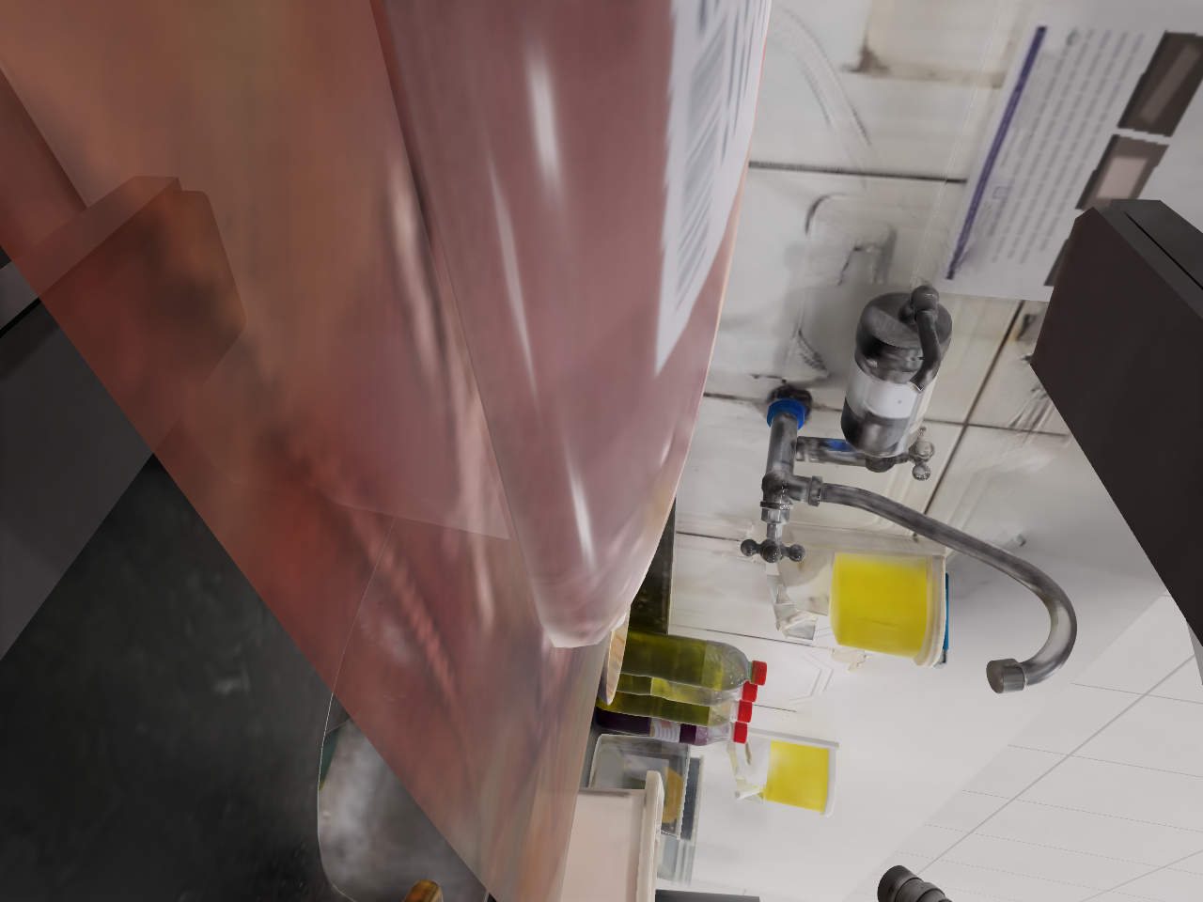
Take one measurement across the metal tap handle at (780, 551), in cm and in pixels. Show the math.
True size ≈ 5.5 cm
Opposite edges: (740, 548), (806, 554)
Size in pixels = √((806 − 740)² + (554 − 548)²) = 66 px
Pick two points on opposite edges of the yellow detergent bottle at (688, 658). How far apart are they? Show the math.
True size ≈ 6.0 cm
Opposite edges: (684, 683), (692, 637)
Size in pixels = √((692 − 684)² + (683 − 637)²) = 47 px
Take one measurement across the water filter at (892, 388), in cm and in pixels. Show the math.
True size ≈ 6.7 cm
Opposite edges: (850, 366), (927, 406)
Size in pixels = √((927 − 850)² + (406 − 366)²) = 87 px
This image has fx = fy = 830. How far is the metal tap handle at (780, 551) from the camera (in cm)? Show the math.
Depth = focal length × true size / size in pixels = 830 × 5.5 / 66 = 69.2 cm
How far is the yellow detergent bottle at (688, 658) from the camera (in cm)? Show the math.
Depth = focal length × true size / size in pixels = 830 × 6.0 / 47 = 106.0 cm
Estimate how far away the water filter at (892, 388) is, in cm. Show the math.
Depth = focal length × true size / size in pixels = 830 × 6.7 / 87 = 63.9 cm
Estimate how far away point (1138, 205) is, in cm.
7.1
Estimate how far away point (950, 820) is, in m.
1.596
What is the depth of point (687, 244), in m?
0.104
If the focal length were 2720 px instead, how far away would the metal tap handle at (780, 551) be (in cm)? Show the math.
Depth = focal length × true size / size in pixels = 2720 × 5.5 / 66 = 226.7 cm
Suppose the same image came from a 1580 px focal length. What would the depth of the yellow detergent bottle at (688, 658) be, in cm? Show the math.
Depth = focal length × true size / size in pixels = 1580 × 6.0 / 47 = 201.7 cm
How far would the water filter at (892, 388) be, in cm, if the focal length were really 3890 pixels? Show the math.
Depth = focal length × true size / size in pixels = 3890 × 6.7 / 87 = 299.6 cm
